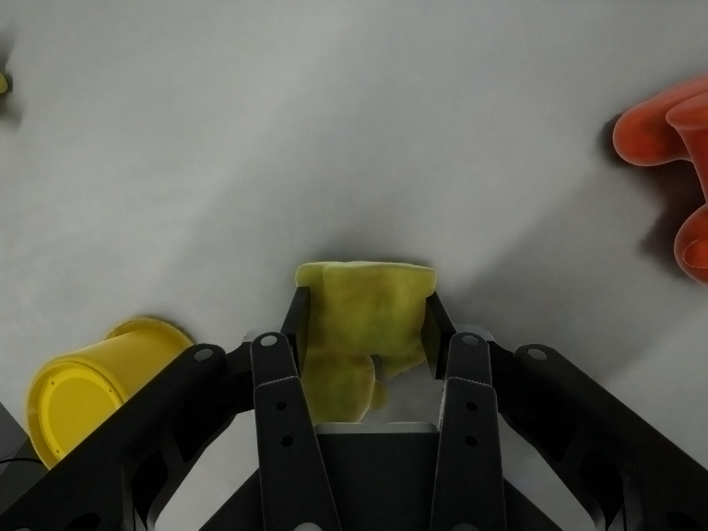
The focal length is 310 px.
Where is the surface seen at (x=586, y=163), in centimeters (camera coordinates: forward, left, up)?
(13.8, -10.4, 4.6)

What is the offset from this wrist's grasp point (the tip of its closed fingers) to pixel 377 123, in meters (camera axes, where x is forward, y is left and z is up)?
(0.010, -0.007, 0.089)

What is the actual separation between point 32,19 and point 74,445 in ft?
0.851

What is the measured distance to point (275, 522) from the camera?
0.050m

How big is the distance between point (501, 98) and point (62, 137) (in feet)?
0.860

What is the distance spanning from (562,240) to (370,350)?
0.336ft

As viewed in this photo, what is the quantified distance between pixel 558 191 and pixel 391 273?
88mm

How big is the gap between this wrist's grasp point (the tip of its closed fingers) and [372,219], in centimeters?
4.3

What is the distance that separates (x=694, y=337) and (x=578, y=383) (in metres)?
0.104

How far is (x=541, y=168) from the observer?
14.2 centimetres

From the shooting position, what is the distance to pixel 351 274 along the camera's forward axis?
0.410 feet

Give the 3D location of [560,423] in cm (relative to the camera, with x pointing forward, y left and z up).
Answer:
(9.1, -6.1, -4.7)

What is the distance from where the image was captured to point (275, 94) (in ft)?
0.547

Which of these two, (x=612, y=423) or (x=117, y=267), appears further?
(x=117, y=267)

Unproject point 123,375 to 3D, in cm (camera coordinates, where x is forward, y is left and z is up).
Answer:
(15.1, 11.3, -5.4)

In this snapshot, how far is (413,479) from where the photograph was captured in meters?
0.063

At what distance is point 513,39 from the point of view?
0.141 meters

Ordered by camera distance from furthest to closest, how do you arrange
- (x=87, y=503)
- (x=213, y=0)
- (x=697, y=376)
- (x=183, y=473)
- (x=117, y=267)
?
(x=117, y=267)
(x=213, y=0)
(x=697, y=376)
(x=183, y=473)
(x=87, y=503)

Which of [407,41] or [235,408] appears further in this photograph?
[407,41]

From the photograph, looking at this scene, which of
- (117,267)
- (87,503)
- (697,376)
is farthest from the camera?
(117,267)

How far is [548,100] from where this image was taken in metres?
0.140

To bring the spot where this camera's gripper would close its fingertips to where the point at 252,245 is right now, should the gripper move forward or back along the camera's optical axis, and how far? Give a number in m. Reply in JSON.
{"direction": "forward", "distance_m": 0.029}

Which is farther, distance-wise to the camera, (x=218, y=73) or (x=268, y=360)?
(x=218, y=73)

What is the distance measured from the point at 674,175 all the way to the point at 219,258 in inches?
8.81

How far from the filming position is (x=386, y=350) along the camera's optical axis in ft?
0.441

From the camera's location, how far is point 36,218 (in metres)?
0.208

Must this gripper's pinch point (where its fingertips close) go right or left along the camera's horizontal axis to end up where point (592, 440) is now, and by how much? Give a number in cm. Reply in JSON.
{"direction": "right", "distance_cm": 5.2}
